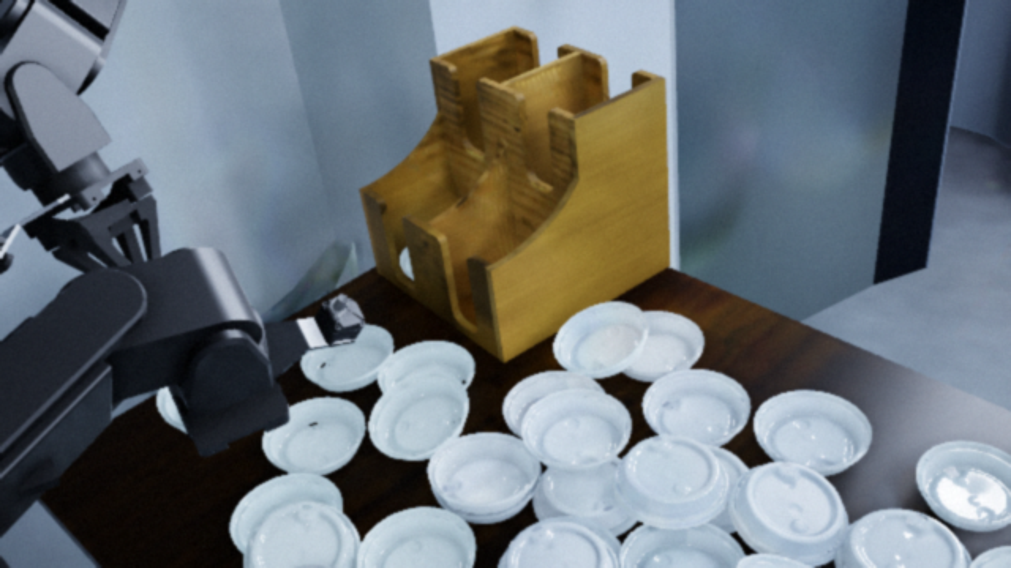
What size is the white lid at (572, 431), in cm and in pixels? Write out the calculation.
True span ≈ 9.0 cm
Opposite edges: (521, 431), (630, 431)
Apparent span = 630 - 521 = 109 px
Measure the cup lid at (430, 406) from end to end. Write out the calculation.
True span ≈ 9.1 cm
Opposite edges: (377, 447), (462, 383)
Apparent span = √((462 - 377)² + (447 - 383)²) = 106 px
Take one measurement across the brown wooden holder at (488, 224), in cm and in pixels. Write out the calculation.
True span ≈ 30.6 cm
Opposite edges: (459, 329), (606, 58)
Apparent span = √((606 - 459)² + (329 - 58)²) = 308 px
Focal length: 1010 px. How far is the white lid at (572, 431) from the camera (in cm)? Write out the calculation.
Depth = focal length · true span / apparent span = 1010 · 9.0 / 109 = 83.4 cm
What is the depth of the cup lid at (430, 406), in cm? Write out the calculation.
Depth = focal length · true span / apparent span = 1010 · 9.1 / 106 = 86.7 cm
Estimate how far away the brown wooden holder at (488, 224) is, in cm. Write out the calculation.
Depth = focal length · true span / apparent span = 1010 · 30.6 / 308 = 100.3 cm
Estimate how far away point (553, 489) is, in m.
0.806
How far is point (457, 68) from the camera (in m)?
1.067
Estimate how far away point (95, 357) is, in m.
0.548
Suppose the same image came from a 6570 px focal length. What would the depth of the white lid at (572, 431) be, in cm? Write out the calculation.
Depth = focal length · true span / apparent span = 6570 · 9.0 / 109 = 542.5 cm
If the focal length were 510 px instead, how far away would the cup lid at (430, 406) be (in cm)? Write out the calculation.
Depth = focal length · true span / apparent span = 510 · 9.1 / 106 = 43.8 cm
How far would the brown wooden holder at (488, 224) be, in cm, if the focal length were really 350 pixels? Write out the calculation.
Depth = focal length · true span / apparent span = 350 · 30.6 / 308 = 34.8 cm
